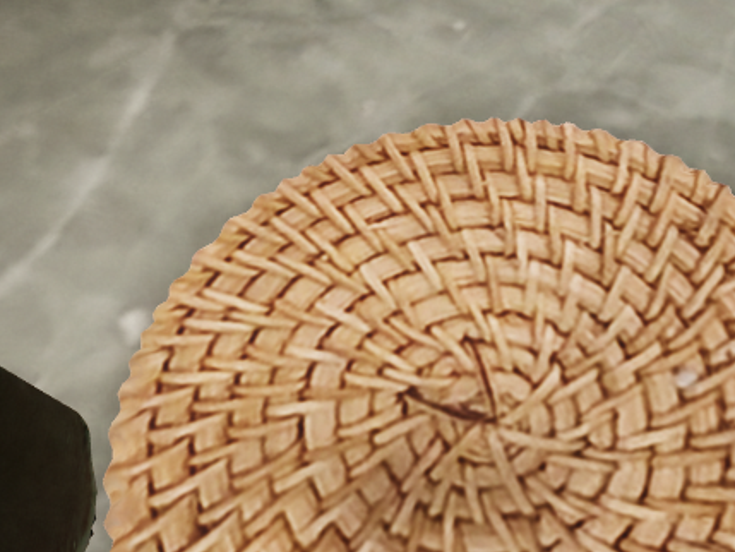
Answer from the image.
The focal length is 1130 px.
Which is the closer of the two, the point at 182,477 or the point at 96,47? the point at 182,477
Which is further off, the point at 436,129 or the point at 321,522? the point at 436,129
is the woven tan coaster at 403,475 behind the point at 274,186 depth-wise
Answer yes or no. no
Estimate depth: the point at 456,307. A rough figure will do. 6 inches
